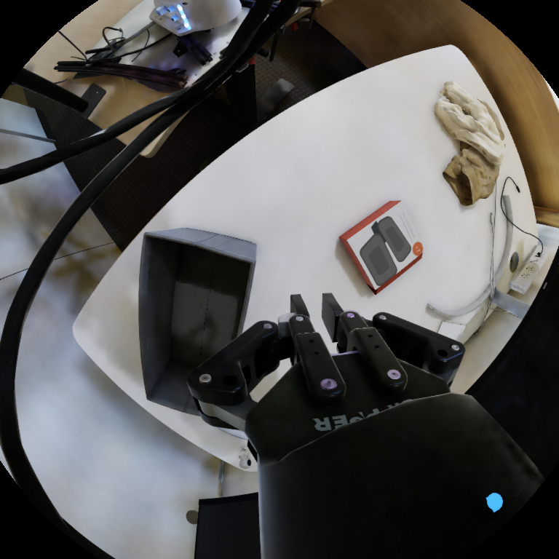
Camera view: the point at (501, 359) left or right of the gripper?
right
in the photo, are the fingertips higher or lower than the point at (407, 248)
Lower
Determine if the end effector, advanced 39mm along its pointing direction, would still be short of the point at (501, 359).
No
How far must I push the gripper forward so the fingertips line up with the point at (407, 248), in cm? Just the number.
19.2
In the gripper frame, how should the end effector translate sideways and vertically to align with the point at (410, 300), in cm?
right by 27.3 and down by 11.0
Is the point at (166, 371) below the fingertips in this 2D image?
Yes
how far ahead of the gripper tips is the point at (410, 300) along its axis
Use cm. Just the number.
23.1
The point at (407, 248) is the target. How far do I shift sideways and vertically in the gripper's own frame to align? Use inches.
right by 8.5 and up by 0.5
